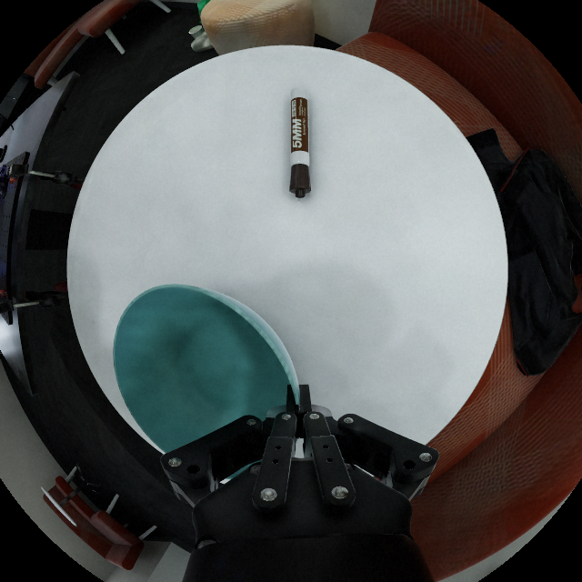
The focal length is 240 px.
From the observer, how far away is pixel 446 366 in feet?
0.66

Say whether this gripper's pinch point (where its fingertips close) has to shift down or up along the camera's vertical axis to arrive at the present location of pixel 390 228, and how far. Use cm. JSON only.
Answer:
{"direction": "up", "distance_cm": 13.4}

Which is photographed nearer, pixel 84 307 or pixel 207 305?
pixel 207 305

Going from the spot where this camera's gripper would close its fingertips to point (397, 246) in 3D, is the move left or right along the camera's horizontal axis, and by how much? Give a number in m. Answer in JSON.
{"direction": "right", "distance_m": 0.091}

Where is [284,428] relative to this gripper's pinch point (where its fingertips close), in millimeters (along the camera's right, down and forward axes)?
(-8, -7, -57)

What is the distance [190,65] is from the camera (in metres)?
0.86

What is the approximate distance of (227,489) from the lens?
0.224ft

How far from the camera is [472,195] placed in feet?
0.59

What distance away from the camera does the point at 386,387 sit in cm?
21.3

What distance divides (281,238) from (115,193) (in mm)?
238

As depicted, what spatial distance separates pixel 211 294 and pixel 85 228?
289mm

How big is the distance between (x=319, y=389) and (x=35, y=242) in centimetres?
55.4

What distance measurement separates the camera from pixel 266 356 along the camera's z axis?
8.13 inches

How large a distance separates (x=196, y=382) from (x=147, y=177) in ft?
0.79

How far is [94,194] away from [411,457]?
17.03 inches

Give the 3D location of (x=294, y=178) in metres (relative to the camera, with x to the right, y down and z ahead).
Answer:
(0.003, -0.095, 0.187)

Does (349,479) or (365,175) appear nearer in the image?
(349,479)

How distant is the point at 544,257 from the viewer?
326 millimetres

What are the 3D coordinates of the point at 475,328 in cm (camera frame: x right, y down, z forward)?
(19.0, 3.9, 19.3)

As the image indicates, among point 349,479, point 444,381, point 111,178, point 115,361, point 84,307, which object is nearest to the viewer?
point 349,479

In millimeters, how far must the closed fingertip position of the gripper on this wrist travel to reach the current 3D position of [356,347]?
78

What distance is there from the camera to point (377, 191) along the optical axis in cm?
19.4

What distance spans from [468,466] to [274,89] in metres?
0.94

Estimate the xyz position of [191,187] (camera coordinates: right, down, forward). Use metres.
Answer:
(-0.104, -0.108, 0.219)

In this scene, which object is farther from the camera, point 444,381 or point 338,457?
point 444,381

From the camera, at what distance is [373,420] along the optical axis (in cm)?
21.9

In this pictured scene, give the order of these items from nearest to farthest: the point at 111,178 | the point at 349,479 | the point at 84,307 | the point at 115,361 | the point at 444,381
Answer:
the point at 349,479, the point at 115,361, the point at 444,381, the point at 111,178, the point at 84,307
